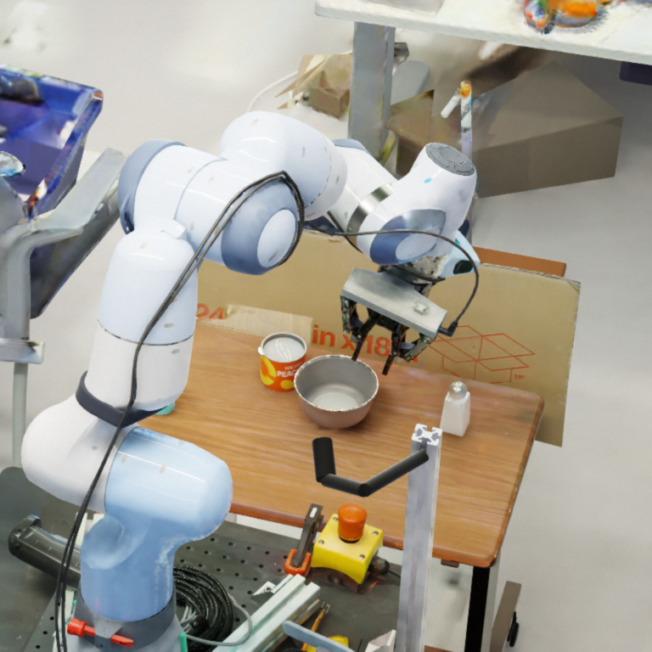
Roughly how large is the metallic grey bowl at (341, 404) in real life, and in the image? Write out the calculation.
Physical size ≈ 11.8 cm
Opposite edges: (296, 391), (377, 391)
Size in pixels = 377 − 296 = 81 px
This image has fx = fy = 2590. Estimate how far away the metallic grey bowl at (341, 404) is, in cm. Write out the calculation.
Distance from the camera = focal length × physical size ÷ size in pixels = 2590 × 11.8 ÷ 81 = 377.3 cm
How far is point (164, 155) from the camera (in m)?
2.913
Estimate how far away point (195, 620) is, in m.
3.280
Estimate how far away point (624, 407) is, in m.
4.803
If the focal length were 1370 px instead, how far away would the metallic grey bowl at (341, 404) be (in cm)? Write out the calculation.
Distance from the camera = focal length × physical size ÷ size in pixels = 1370 × 11.8 ÷ 81 = 199.6 cm
